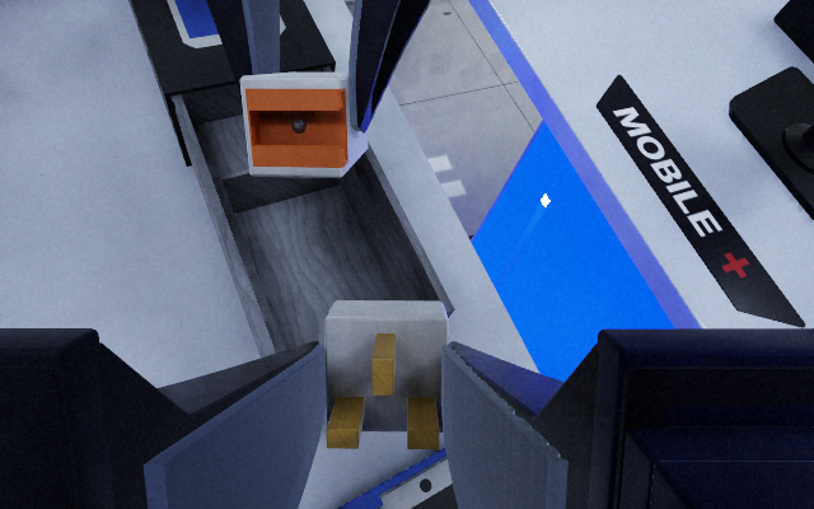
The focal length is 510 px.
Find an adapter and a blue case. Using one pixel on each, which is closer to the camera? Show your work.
Adapter: at (282, 135), depth ~ 14.0 cm
Blue case: at (373, 500), depth ~ 17.7 cm
Comparison: 14.0 < 17.7
Closer: adapter
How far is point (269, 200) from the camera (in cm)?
22.7
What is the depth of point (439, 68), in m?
1.369
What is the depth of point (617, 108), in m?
0.320
